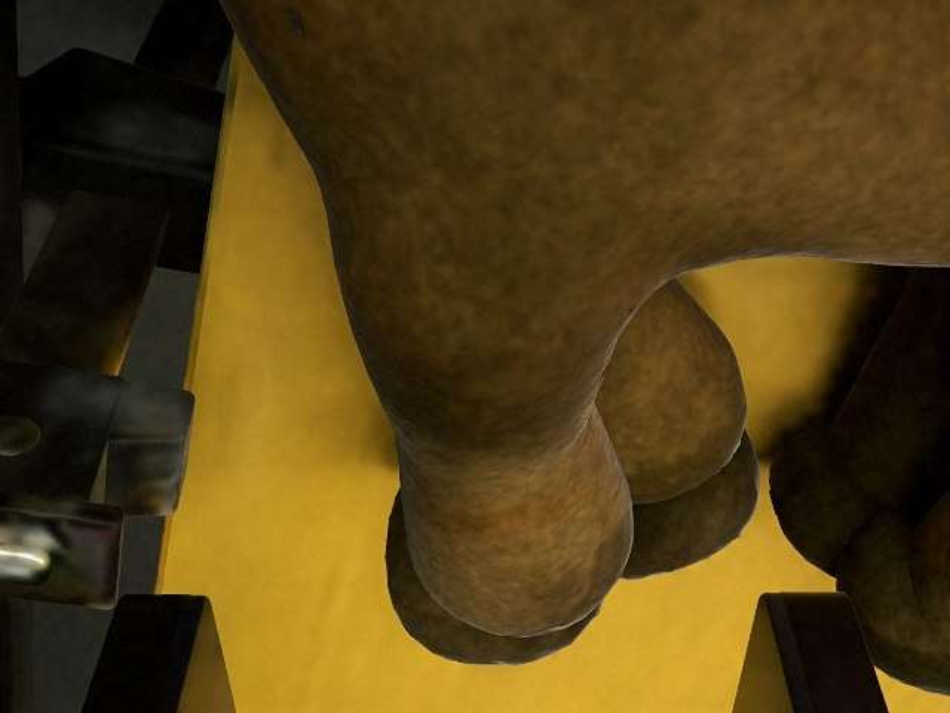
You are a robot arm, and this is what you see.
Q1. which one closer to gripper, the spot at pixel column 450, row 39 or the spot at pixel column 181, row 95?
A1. spot at pixel column 450, row 39

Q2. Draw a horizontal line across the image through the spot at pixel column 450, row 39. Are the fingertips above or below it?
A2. Below

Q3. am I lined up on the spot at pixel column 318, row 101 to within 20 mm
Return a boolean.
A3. False

